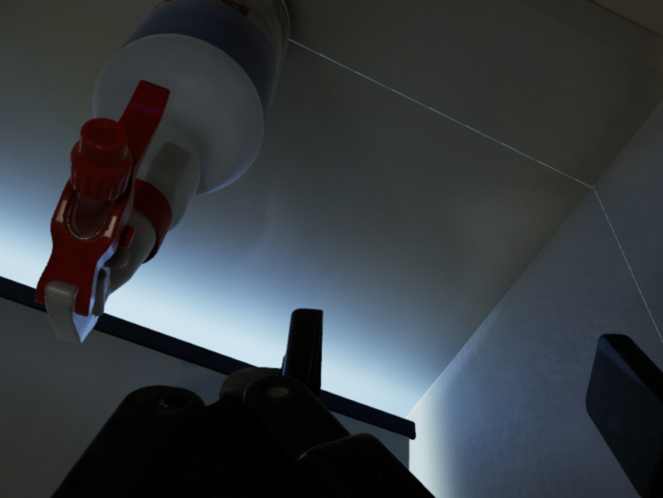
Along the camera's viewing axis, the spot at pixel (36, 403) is 51.4 centimetres out.
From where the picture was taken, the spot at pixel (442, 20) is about 44.7 centimetres away.
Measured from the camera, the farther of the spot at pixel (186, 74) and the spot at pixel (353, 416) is the spot at pixel (353, 416).
